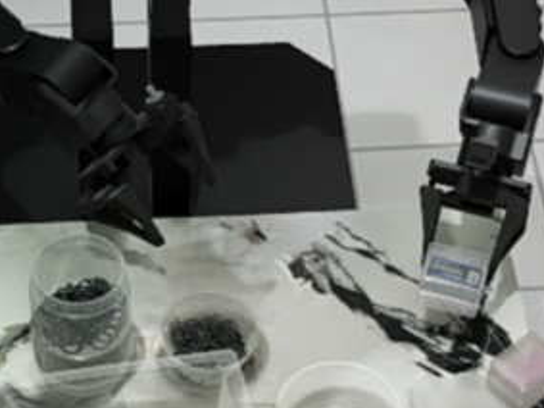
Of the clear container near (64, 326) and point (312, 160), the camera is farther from point (312, 160).
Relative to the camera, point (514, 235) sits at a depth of 1.80m.
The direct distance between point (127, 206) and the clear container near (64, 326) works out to 0.16m.
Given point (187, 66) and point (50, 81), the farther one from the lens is point (187, 66).
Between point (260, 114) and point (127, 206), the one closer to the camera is point (127, 206).
